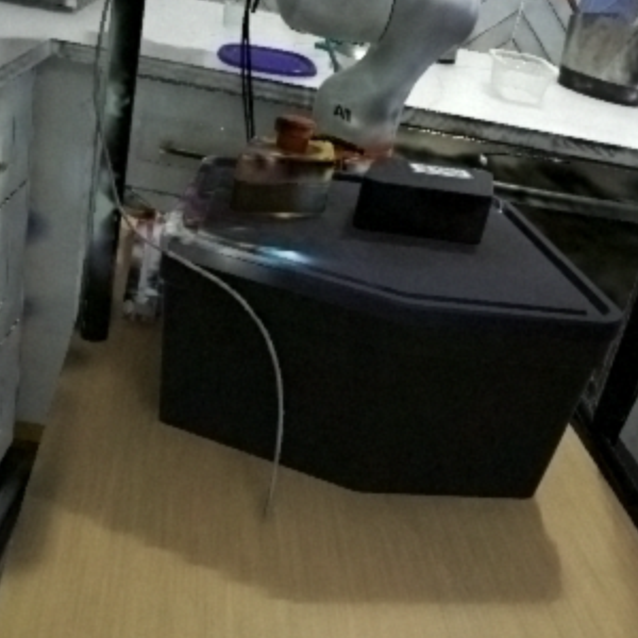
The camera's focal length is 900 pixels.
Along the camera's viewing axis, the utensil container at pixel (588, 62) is 179 cm out.
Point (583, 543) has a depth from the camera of 84 cm.
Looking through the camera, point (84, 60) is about 146 cm away.
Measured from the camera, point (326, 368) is 78 cm away.
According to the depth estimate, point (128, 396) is 91 cm from the camera.
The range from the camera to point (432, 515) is 83 cm.
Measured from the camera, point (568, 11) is 200 cm away.
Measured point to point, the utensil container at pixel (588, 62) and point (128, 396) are 128 cm apart.
